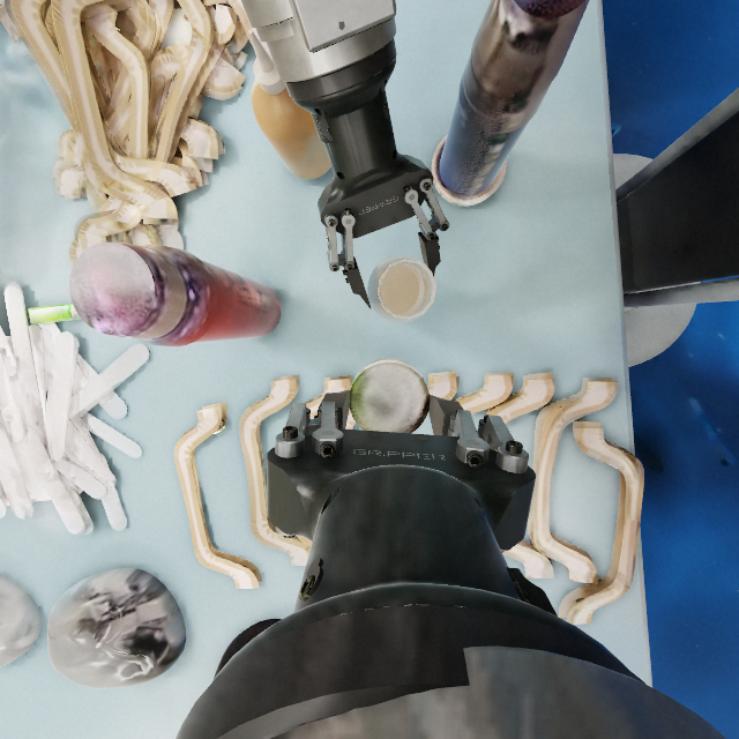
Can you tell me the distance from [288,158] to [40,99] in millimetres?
372

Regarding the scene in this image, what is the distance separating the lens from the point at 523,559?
1.507 ft

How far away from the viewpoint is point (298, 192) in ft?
1.444

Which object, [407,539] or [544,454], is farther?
[544,454]

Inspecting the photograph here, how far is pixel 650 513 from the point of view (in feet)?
3.875

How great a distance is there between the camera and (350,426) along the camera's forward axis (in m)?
0.459

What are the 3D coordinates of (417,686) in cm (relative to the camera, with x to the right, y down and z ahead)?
(0.4, 2.9, 3.1)

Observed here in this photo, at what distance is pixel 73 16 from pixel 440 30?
0.409 m

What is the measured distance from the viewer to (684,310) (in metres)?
0.861

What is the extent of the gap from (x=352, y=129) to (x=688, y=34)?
1.495 meters

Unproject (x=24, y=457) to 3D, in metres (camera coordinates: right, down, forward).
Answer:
(-0.491, 0.126, 0.490)

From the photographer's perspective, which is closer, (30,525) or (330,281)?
(330,281)

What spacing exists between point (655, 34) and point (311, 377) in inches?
58.09

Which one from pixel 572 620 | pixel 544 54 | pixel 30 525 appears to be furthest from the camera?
pixel 30 525

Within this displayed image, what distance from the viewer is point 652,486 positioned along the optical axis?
46.08 inches

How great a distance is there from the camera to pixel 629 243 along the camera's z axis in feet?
1.809

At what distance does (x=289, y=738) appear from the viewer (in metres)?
0.031
